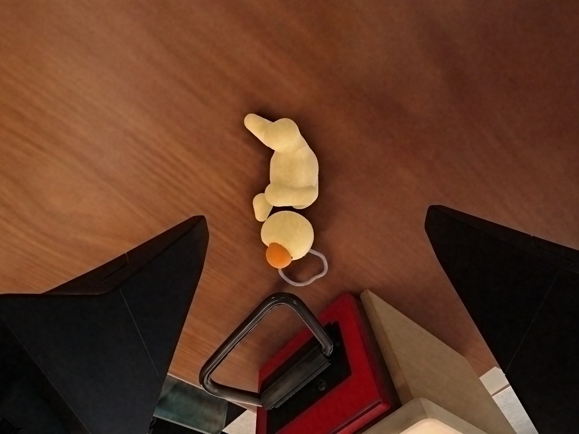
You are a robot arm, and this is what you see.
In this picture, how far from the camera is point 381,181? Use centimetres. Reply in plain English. 18.7 centimeters from the camera.
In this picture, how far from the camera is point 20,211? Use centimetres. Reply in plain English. 18.5 centimeters from the camera.
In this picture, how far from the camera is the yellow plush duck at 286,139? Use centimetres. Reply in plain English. 14.3 centimeters from the camera.
